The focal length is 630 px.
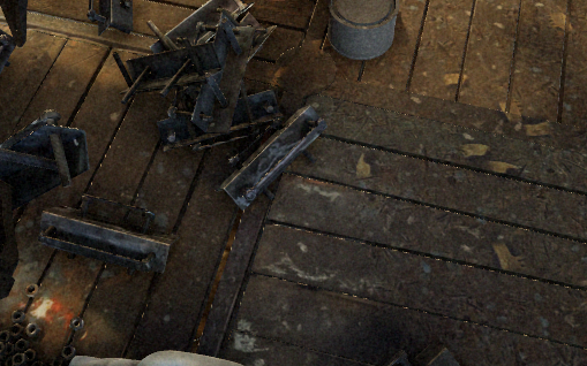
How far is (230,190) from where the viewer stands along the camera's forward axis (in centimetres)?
70.8

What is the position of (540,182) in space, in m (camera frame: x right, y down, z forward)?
(0.290, -0.001, 0.738)

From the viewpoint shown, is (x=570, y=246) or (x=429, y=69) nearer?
(x=570, y=246)

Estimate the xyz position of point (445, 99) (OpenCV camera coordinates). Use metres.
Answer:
(0.193, -0.106, 0.798)

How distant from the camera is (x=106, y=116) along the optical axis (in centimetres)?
79.9

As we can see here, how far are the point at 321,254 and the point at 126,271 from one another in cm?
21.7

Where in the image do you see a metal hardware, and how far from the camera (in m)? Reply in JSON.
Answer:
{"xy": [87, 251], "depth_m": 0.673}

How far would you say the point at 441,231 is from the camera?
0.709 metres

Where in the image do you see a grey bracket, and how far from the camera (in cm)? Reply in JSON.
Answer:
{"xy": [66, 161], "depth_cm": 48.4}

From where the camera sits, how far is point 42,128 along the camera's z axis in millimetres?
467

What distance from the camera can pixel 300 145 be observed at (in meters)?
0.721

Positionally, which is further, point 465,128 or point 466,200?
point 465,128

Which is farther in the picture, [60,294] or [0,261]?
[60,294]

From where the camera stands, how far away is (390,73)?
820 mm

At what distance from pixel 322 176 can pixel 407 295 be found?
0.565ft

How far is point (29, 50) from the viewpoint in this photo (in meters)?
0.857

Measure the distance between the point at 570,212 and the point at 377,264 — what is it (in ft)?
0.758

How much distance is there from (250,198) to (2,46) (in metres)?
0.396

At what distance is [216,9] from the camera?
2.821 ft

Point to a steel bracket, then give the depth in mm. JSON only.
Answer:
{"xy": [253, 169], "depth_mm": 721}
